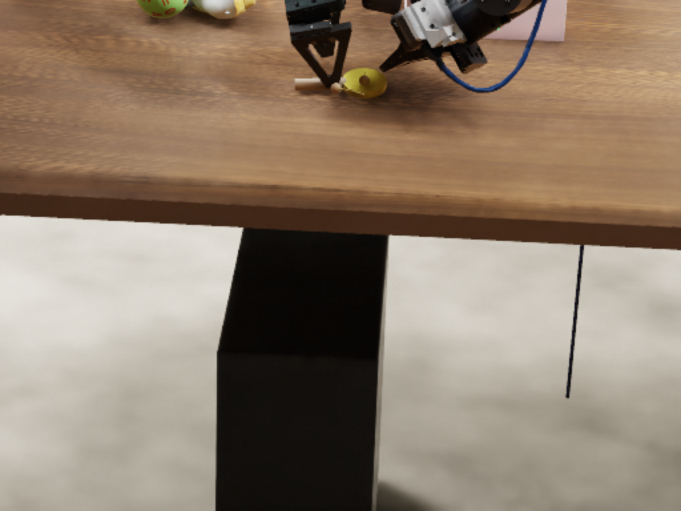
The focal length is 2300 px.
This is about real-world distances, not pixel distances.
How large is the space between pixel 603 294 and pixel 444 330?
300 millimetres

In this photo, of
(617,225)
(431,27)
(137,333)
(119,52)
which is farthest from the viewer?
(137,333)

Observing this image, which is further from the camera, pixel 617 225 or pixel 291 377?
pixel 291 377

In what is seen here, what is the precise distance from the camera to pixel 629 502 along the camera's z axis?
3.198 meters

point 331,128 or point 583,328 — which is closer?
point 331,128

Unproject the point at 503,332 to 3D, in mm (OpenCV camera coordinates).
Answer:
(258, 121, 3638)

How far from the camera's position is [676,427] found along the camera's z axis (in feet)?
11.110

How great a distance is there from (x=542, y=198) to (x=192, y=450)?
1099 millimetres

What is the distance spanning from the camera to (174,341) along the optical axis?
3.576 meters

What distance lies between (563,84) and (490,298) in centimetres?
116.5

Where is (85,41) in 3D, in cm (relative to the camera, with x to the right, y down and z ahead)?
(-29.7, -24.9, 267.6)

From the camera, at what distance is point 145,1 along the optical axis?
272.3 centimetres

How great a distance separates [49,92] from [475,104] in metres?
0.471

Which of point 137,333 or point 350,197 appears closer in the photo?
point 350,197

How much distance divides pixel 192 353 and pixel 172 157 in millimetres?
1184

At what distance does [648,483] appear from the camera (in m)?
3.244

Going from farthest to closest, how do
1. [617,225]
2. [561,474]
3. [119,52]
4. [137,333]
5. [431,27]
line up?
[137,333], [561,474], [119,52], [431,27], [617,225]

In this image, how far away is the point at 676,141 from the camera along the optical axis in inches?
97.14

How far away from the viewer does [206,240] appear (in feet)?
12.796

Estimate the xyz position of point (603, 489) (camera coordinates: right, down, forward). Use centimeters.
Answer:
(36.9, 32.8, 322.7)

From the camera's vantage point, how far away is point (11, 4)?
2.779m

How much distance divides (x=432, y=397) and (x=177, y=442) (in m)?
0.403

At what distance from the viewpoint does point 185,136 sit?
243.8 cm
